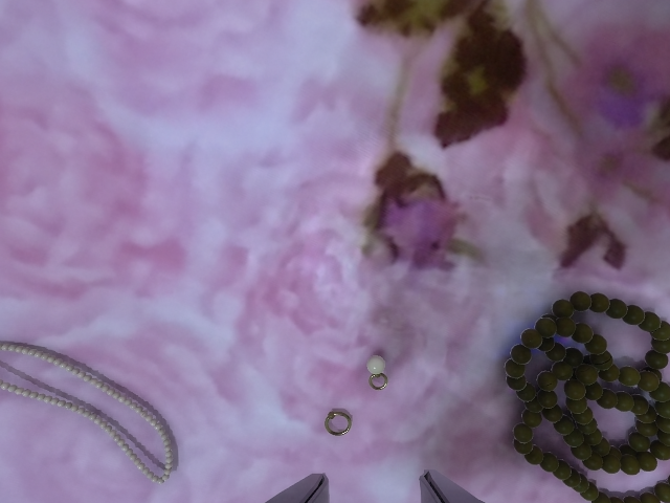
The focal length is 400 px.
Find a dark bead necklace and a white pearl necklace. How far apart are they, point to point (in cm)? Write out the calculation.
Dark bead necklace: at (659, 423), depth ~ 17.5 cm
White pearl necklace: at (137, 409), depth ~ 18.7 cm
Offset across the image ~ 23.4 cm
Depth offset = 18.7 - 17.5 = 1.2 cm
Total distance = sqrt(offset across the image**2 + depth offset**2) = sqrt(23.4**2 + 1.2**2) = 23.4 cm
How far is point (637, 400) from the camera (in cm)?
17.6
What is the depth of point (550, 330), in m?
0.165
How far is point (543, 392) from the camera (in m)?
0.177
